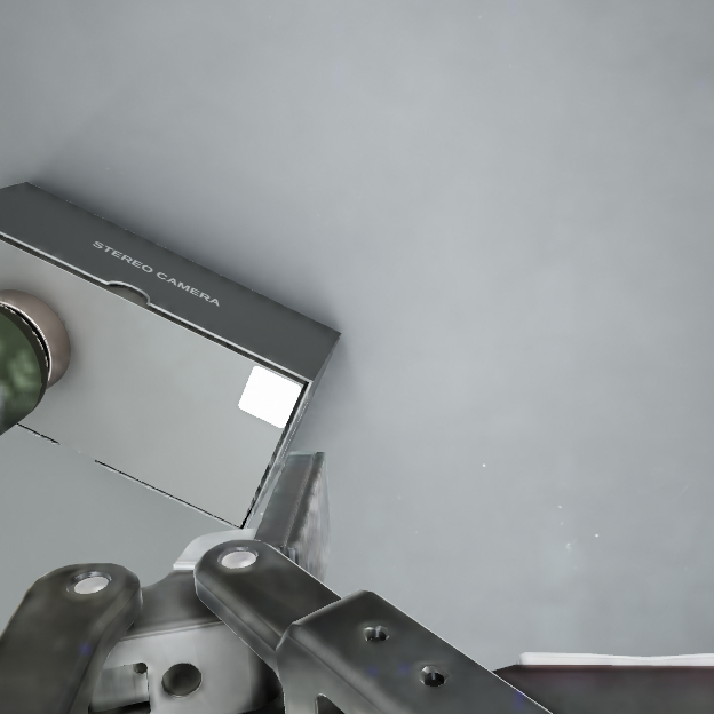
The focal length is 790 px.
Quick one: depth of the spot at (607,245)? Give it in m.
0.412
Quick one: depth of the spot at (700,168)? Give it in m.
0.391
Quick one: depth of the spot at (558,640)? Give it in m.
0.503
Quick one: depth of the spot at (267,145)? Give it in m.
0.427
